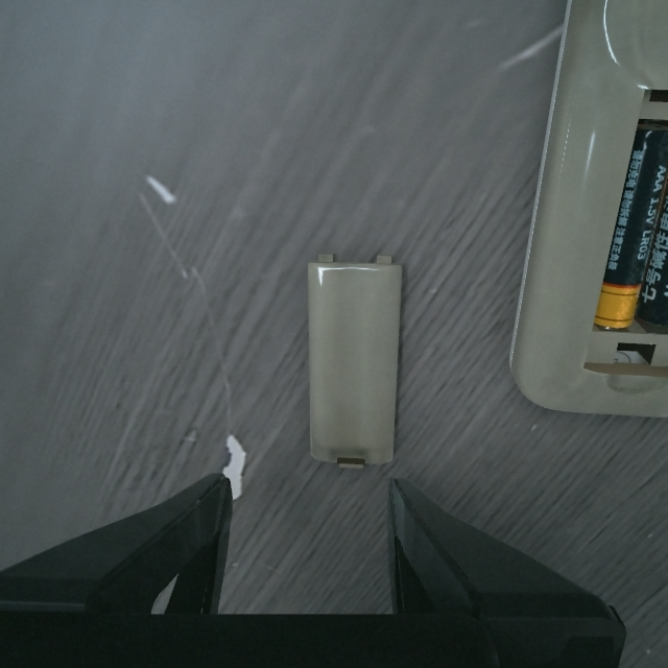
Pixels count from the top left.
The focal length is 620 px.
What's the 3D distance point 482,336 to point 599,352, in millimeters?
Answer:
31
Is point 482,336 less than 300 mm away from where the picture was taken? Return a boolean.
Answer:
true
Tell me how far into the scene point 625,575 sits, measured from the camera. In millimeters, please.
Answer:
196
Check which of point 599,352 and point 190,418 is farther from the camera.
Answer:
point 190,418
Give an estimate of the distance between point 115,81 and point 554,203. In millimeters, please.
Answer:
105
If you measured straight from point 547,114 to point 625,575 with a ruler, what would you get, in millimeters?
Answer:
144
